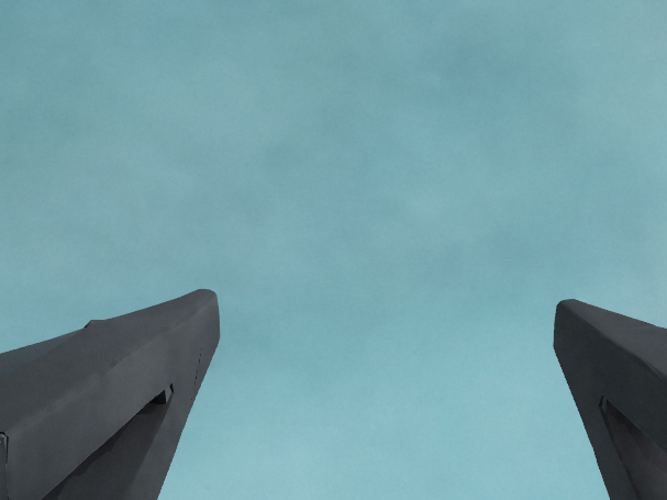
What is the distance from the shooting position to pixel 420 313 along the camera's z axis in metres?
0.269

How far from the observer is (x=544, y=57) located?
292mm

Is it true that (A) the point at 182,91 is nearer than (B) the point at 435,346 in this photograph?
No

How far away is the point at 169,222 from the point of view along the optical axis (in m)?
0.285

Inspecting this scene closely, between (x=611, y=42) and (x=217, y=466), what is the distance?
0.592 ft

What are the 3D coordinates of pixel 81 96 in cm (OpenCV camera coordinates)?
(-8.3, -5.1, 30.1)

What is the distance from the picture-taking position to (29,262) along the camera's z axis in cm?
28.4

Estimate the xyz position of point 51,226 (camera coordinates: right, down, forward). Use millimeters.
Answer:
(-88, -7, 287)

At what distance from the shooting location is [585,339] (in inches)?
5.94

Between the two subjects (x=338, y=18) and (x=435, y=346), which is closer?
(x=435, y=346)

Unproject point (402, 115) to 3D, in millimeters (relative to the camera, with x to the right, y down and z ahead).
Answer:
(22, -43, 289)

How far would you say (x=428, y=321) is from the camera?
268 millimetres

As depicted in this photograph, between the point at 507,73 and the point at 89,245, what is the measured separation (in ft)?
0.468

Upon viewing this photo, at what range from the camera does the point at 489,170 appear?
0.281 m

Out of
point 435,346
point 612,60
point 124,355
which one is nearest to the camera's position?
point 124,355

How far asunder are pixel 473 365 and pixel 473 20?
115mm

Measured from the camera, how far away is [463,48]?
29.5 centimetres

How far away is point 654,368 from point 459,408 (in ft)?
0.462

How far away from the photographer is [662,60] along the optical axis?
0.288 m

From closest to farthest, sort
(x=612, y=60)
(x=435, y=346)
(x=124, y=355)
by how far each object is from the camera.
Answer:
1. (x=124, y=355)
2. (x=435, y=346)
3. (x=612, y=60)

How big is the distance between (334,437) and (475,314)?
5.4cm

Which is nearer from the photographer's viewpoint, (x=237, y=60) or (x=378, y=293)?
(x=378, y=293)

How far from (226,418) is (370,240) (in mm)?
68
